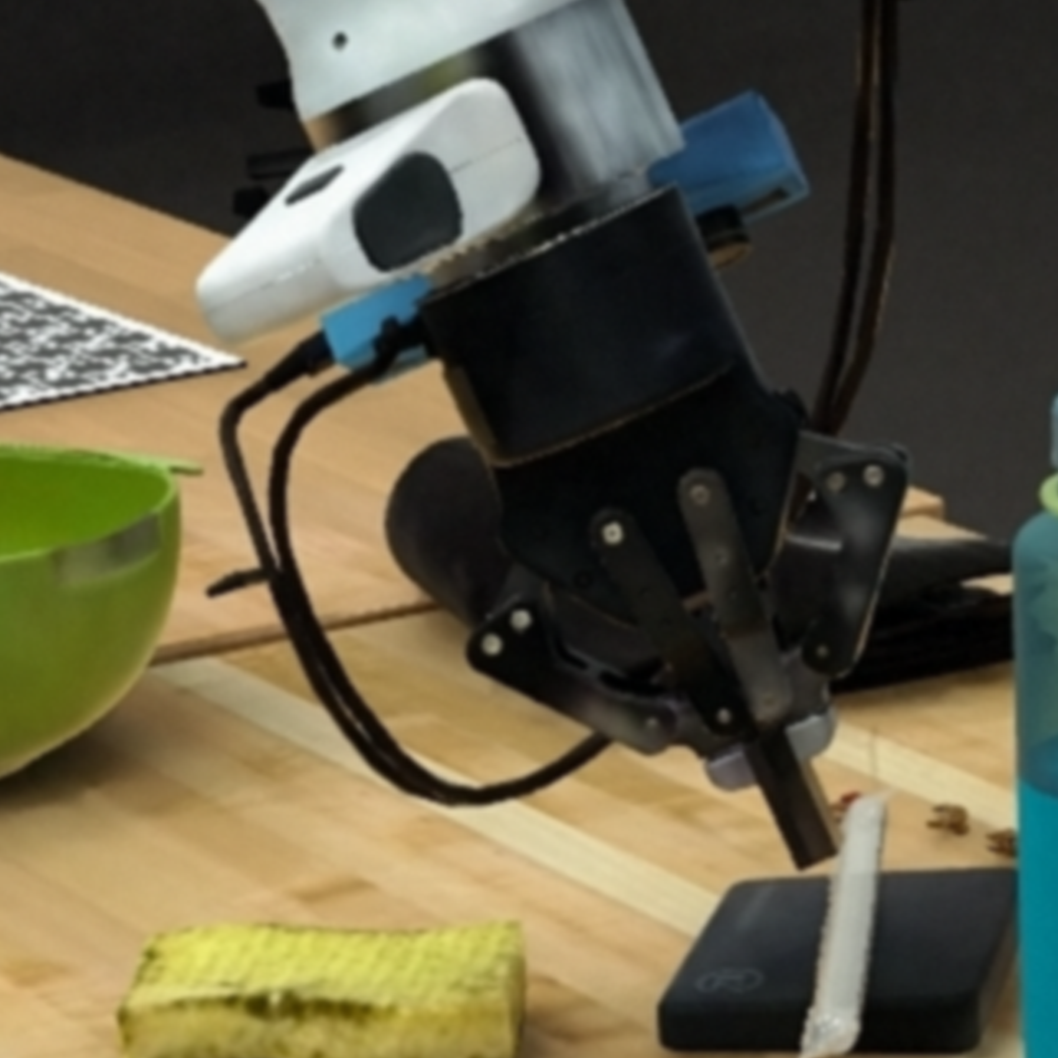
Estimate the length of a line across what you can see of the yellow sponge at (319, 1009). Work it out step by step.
True span ≈ 11.5 cm
Edge pixels: (115, 1012), (525, 1007)
Span in pixels = √((525 − 115)² + (1012 − 1007)²) = 410 px
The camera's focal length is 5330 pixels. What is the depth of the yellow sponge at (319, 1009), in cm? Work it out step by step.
Distance = focal length × true span / span in pixels = 5330 × 11.5 / 410 = 149.5 cm
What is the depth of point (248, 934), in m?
1.554
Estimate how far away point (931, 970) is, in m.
1.522
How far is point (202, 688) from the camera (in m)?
1.912
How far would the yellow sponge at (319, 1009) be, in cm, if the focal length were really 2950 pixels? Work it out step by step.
Distance = focal length × true span / span in pixels = 2950 × 11.5 / 410 = 82.7 cm
